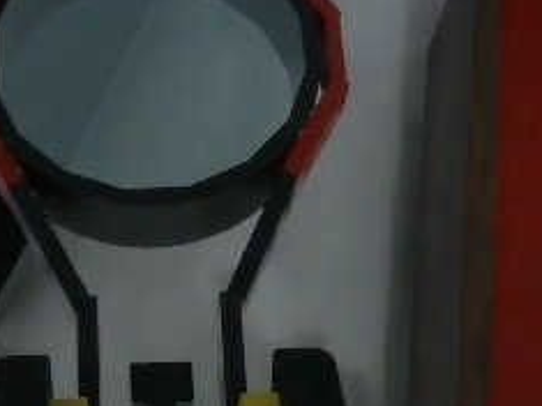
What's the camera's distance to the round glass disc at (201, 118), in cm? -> 19.6 cm
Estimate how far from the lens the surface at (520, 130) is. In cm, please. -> 22.8 cm
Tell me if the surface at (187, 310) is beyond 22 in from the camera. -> no
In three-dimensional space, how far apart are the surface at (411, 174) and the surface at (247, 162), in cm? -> 8.9 cm
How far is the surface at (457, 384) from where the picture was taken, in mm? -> 206 mm
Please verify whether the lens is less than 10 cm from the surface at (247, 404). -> no
